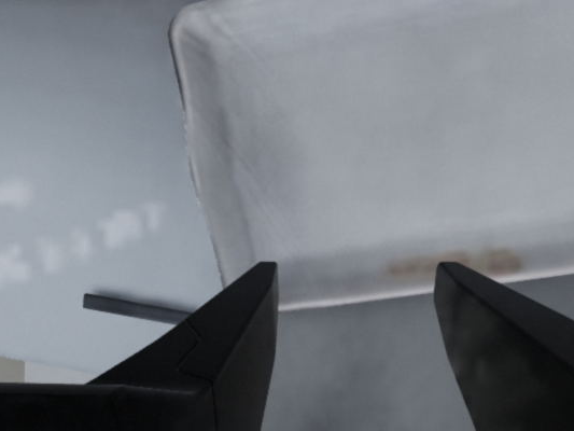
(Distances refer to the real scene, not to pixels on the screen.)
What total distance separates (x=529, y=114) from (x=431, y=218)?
0.057 meters

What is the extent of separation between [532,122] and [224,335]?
178 millimetres

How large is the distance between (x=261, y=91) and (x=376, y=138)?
0.174 ft

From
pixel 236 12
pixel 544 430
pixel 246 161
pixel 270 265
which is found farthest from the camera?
pixel 246 161

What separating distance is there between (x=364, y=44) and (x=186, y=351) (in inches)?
6.40

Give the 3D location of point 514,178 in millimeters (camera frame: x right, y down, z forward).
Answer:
(97, -16, 204)

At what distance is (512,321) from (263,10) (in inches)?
6.06

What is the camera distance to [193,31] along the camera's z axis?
0.188 meters

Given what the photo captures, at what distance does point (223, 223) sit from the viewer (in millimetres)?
206

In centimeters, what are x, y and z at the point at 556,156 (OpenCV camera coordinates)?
(11.3, -2.5, 20.1)

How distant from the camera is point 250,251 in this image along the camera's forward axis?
8.44 inches

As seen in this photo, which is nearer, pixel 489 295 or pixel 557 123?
pixel 489 295

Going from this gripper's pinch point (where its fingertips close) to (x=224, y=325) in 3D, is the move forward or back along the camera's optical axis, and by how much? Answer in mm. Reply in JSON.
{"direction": "back", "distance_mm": 36}

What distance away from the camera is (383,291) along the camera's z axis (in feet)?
0.682

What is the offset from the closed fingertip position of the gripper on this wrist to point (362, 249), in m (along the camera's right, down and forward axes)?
(0.018, 0.000, 0.105)

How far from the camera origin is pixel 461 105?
19.7 cm

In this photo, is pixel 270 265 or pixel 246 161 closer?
pixel 270 265

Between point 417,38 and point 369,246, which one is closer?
point 417,38

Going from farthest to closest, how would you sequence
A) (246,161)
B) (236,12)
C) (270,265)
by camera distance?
(246,161) → (236,12) → (270,265)

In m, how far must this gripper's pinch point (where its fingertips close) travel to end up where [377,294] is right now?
0.103

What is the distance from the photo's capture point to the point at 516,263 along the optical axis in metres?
0.205

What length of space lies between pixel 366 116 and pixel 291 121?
0.105 ft

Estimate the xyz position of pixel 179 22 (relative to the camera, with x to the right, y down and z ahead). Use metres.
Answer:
(-0.042, -0.076, 0.184)

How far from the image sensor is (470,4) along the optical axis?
188 mm

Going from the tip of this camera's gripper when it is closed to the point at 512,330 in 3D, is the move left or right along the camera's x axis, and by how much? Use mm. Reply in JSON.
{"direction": "right", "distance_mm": 19}

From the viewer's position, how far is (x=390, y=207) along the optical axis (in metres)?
0.209

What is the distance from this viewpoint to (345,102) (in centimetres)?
19.9
